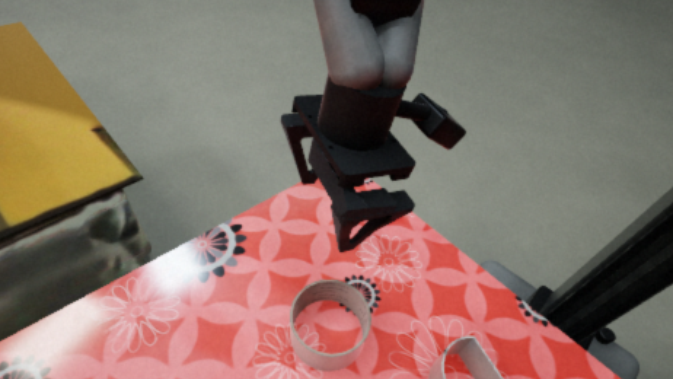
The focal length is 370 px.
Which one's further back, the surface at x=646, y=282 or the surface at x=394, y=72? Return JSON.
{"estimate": "surface at x=646, y=282"}
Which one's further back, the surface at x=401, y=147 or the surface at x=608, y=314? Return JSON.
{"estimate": "surface at x=608, y=314"}
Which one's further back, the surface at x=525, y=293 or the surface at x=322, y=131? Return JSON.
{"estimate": "surface at x=525, y=293"}
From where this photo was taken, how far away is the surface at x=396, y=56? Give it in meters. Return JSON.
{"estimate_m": 0.252}
